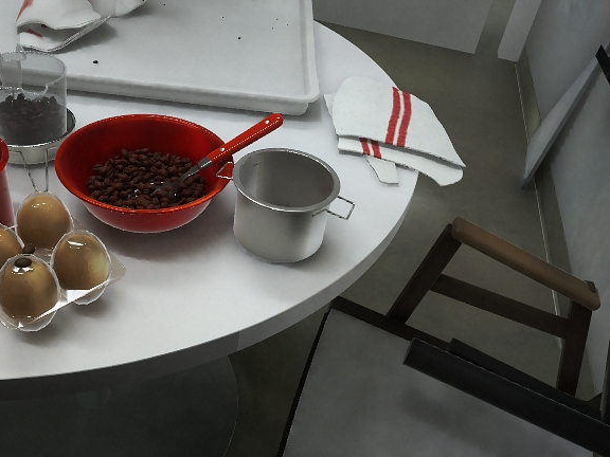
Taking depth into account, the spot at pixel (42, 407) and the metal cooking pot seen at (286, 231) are 877 millimeters apart.
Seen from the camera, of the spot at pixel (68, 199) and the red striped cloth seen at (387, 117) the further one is the red striped cloth seen at (387, 117).
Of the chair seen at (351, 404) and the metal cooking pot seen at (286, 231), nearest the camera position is the metal cooking pot.
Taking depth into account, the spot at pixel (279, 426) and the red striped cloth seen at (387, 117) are 732 millimeters apart.
